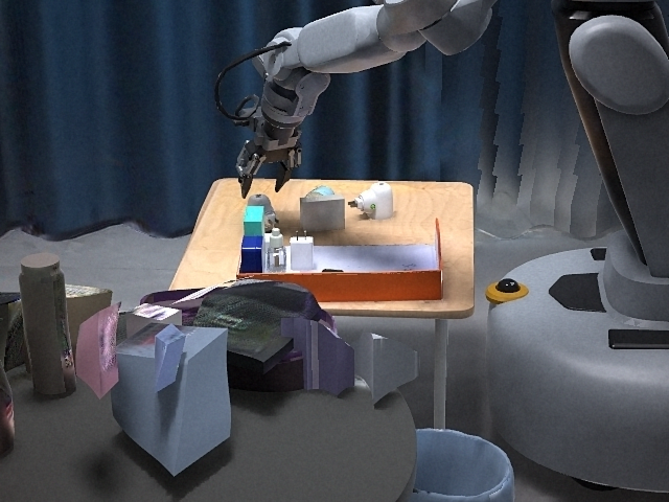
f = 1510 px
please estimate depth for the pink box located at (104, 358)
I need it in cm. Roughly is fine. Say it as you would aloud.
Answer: One hundred sixty-one centimetres.
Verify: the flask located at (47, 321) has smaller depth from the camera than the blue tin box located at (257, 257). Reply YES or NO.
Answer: YES.
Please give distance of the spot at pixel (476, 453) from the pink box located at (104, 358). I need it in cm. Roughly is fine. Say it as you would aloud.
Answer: Sixty-six centimetres.
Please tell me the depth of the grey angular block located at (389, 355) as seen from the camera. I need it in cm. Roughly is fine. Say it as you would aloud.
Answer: One hundred eighty-two centimetres.
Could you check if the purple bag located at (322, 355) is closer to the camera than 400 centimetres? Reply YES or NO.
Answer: YES.
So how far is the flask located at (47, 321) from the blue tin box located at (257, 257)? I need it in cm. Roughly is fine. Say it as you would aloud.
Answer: Forty-eight centimetres.
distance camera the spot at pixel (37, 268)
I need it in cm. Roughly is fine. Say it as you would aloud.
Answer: One hundred seventy-seven centimetres.
